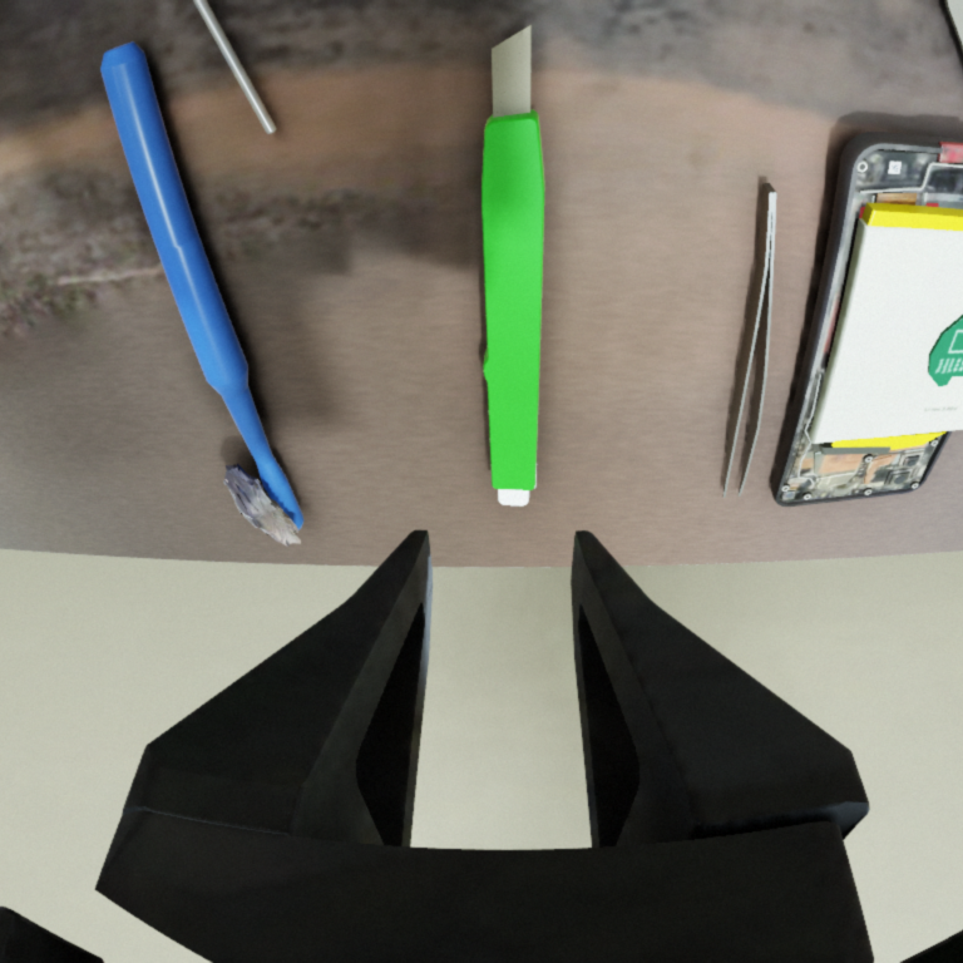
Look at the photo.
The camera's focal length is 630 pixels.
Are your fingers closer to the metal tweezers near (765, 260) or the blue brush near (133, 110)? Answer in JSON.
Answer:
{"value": "metal tweezers"}
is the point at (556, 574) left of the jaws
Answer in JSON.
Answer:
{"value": false}
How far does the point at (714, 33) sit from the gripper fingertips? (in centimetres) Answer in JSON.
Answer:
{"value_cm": 13.1}
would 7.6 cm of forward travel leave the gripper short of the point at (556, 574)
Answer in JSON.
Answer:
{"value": true}
